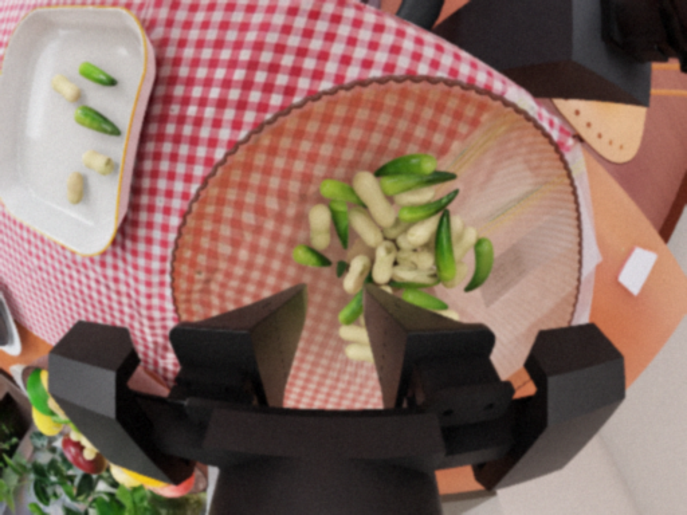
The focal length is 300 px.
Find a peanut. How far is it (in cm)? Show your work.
Pixel: (317, 239)
Edges: (320, 203), (320, 249)
Size in the image = 249 - 203 = 46 px
Real size ≈ 3.3 cm
Distance = focal length · real size / size in the image = 300 · 3.3 / 46 = 21.5 cm
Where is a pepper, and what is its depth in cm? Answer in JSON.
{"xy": [447, 268], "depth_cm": 21.0}
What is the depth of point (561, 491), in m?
0.66
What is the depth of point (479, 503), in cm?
64.5
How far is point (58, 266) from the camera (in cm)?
23.6
